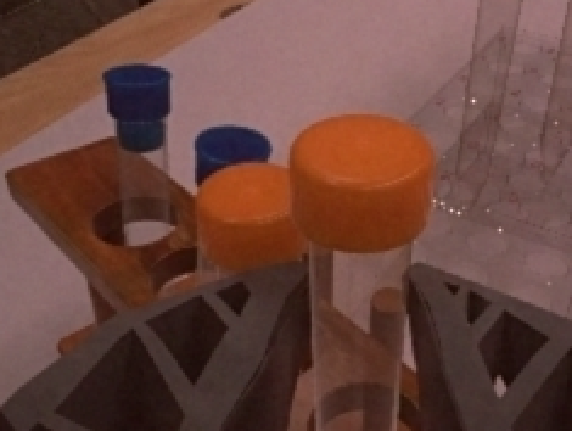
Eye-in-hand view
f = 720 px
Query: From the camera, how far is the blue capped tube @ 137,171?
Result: 0.194 m
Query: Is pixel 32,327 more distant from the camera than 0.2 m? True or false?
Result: True
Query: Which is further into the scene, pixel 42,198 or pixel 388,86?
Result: Pixel 388,86
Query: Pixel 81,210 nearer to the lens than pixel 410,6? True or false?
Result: True
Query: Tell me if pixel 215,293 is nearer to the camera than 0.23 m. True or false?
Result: True
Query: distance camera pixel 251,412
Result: 0.079 m
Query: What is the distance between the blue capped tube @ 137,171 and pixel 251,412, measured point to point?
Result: 0.124 m
